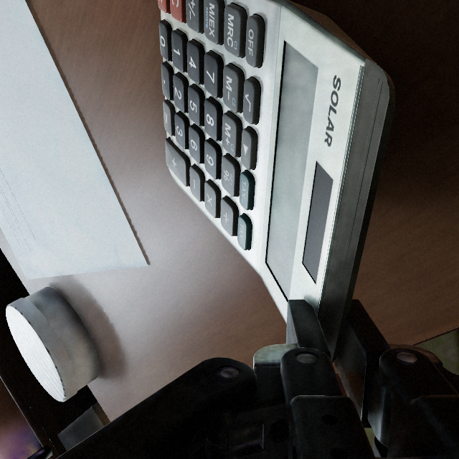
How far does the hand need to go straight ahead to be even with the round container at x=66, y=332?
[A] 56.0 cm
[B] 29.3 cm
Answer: [B] 29.3 cm
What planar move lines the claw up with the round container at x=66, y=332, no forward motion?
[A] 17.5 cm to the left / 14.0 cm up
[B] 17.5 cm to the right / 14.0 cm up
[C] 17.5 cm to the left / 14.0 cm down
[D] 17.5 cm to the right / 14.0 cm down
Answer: [C] 17.5 cm to the left / 14.0 cm down
